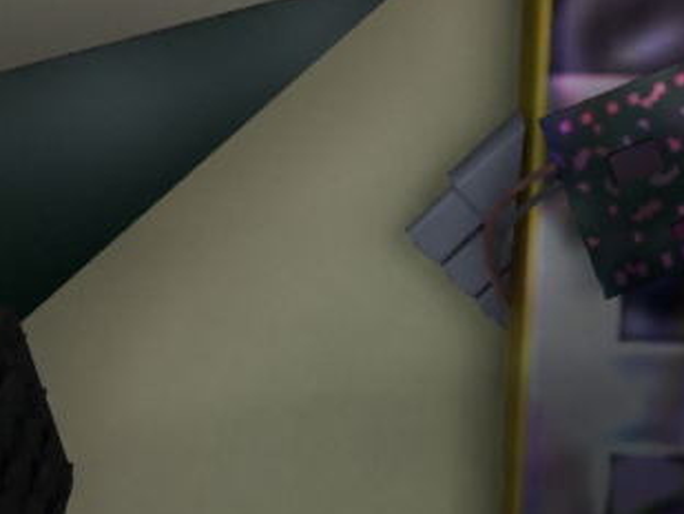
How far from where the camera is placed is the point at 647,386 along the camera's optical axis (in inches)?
5.60

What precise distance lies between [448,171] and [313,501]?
0.052 meters

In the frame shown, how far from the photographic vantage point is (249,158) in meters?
0.151

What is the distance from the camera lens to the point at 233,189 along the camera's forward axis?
152 mm

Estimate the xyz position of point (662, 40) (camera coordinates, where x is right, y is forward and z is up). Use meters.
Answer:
(0.040, 0.134, 0.027)

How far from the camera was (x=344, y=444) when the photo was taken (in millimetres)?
158

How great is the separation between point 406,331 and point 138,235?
4.0 centimetres

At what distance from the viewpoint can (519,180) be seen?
14.1cm

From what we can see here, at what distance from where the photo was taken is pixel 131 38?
0.152m

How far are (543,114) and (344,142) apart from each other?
0.028 m

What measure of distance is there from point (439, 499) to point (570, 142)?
0.058 m

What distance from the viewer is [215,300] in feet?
0.509

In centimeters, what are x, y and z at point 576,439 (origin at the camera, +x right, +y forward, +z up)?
(3.2, 14.4, -2.5)

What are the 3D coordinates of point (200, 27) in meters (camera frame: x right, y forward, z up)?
(-0.019, 0.151, 0.031)

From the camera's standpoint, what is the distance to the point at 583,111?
5.13 inches

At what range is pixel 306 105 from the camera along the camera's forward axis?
0.149 metres

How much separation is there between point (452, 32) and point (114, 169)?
0.165ft
